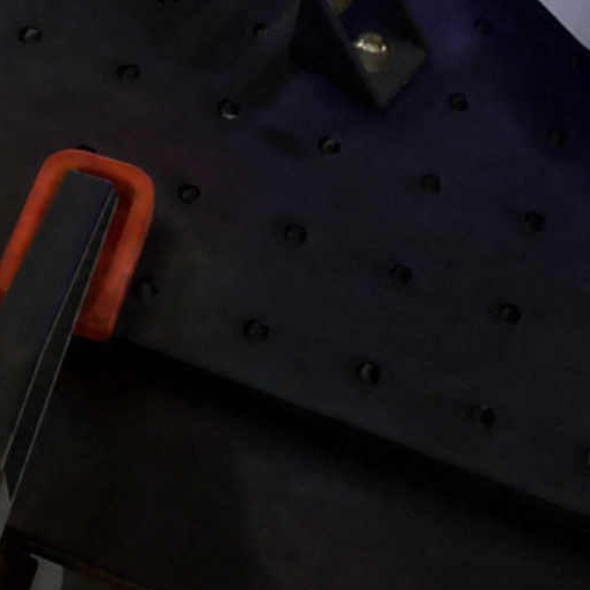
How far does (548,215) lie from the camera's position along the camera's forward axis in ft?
0.834

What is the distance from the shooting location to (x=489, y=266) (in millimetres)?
246

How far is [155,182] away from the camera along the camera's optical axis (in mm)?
242

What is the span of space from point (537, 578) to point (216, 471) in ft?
0.231

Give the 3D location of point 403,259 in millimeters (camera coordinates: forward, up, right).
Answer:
(243, 8, 24)

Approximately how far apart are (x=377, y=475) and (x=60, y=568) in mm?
163

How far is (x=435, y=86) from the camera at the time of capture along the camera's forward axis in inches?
10.44

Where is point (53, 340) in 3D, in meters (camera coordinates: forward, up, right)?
(0.210, -0.009, -0.047)

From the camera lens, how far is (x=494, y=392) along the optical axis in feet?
0.763

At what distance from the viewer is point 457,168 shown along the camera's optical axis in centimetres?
25.6

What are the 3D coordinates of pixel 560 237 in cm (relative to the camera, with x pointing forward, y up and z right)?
(25.2, 1.3, 6.1)

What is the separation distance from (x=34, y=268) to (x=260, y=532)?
0.237 feet

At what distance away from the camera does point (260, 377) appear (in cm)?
22.6

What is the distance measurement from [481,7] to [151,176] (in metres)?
0.100

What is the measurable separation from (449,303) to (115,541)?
8.8cm

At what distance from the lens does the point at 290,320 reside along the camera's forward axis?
0.762 feet

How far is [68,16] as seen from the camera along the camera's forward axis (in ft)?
0.844

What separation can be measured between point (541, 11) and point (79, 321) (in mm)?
147
